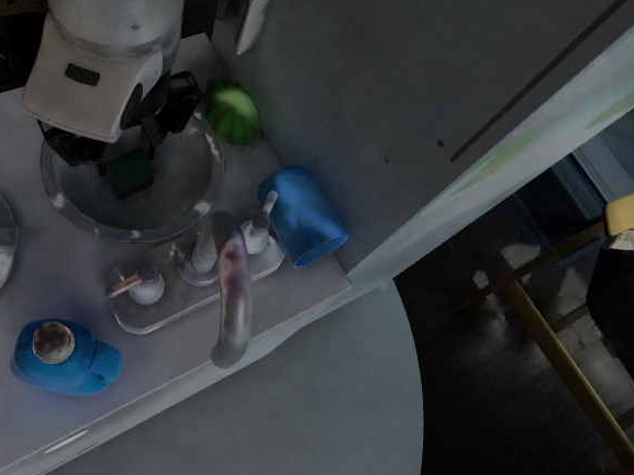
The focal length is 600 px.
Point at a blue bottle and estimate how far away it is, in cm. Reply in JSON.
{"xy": [88, 377], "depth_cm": 41.8}
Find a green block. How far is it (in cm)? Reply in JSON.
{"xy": [135, 173], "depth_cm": 57.4}
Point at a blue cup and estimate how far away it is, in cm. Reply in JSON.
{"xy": [291, 219], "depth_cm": 50.1}
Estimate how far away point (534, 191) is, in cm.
214.3
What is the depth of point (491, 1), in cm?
29.8
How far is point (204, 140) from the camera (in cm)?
58.4
